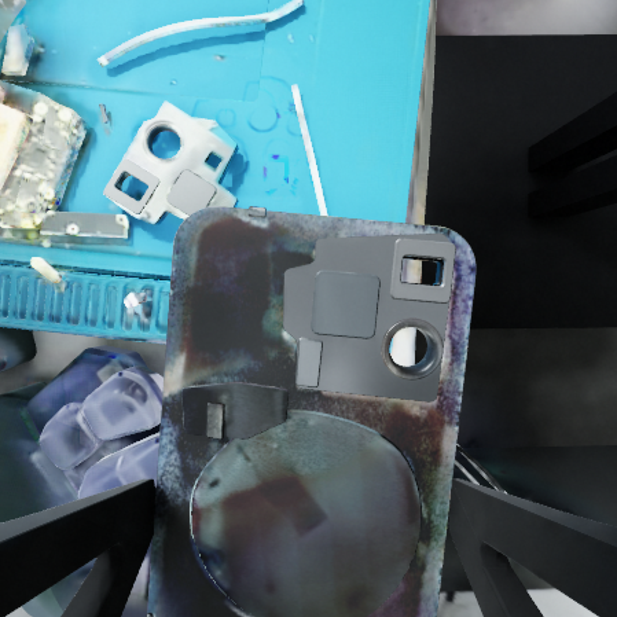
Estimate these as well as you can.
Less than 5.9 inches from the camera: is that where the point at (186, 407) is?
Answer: Yes
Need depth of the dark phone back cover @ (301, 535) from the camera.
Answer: The depth is 3.3 inches.
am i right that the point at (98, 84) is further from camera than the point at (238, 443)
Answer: Yes
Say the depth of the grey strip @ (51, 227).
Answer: Approximately 4.5 inches.
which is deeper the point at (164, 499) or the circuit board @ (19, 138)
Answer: The circuit board @ (19, 138) is farther.
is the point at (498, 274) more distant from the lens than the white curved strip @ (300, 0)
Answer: Yes
